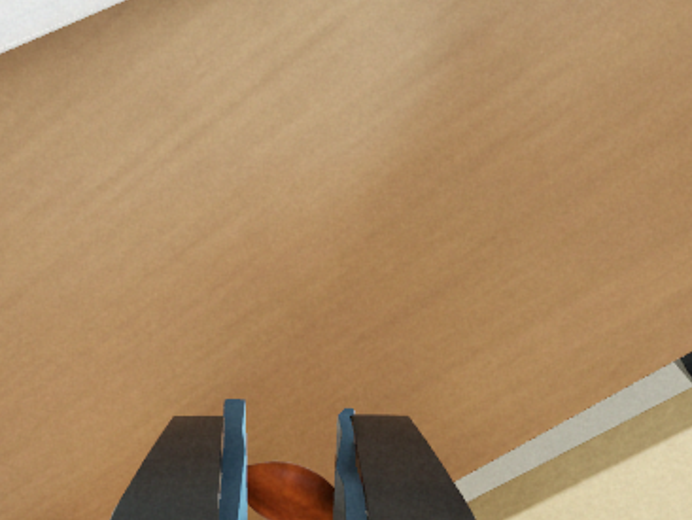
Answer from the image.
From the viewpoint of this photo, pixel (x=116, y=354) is 0.21 m away.
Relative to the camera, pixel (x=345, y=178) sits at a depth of 0.19 m.
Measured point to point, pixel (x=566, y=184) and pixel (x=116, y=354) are 0.13 m apart.
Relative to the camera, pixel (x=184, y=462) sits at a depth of 0.11 m.
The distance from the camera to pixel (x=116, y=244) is 0.19 m.
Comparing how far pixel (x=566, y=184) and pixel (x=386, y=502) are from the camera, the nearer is pixel (x=386, y=502).
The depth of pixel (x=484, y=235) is 0.20 m.
